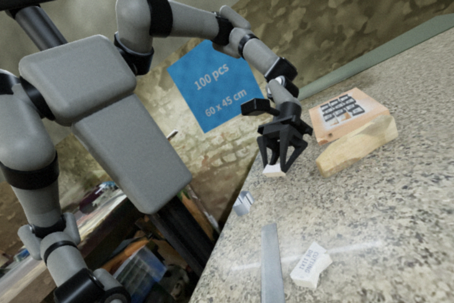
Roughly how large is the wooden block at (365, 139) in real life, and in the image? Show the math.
Real size ~ 14.0 cm
Edges: (317, 168), (394, 122)
Size in the image = sqrt((394 - 317)**2 + (168 - 122)**2) = 90 px
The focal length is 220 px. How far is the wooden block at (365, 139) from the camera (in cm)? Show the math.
Depth = focal length * real size / size in the image = 220 * 14.0 / 90 = 34.2 cm
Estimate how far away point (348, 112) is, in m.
0.523
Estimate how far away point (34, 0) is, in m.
0.462
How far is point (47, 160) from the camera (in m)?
0.417
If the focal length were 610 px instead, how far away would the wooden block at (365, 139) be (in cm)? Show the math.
Depth = focal length * real size / size in the image = 610 * 14.0 / 90 = 94.9 cm
